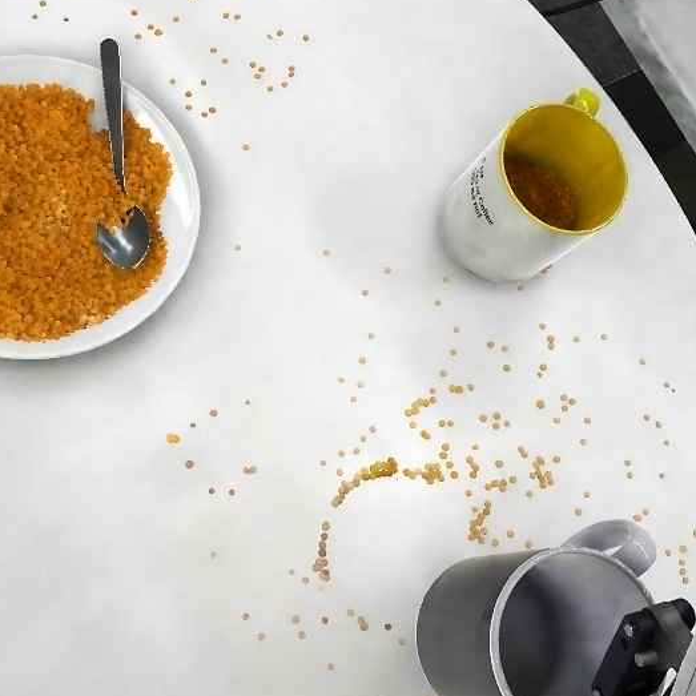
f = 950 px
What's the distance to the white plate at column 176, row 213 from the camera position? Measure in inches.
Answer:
22.2
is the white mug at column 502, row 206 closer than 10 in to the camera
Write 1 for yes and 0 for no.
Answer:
0
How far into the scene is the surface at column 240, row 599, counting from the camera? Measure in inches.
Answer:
21.1
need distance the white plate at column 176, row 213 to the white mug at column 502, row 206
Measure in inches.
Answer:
7.6
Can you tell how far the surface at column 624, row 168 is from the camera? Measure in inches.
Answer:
22.1
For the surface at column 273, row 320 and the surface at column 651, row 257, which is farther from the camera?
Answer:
surface at column 651, row 257
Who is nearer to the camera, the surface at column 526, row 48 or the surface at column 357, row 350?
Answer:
surface at column 357, row 350
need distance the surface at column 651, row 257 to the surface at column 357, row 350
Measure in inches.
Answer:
9.0
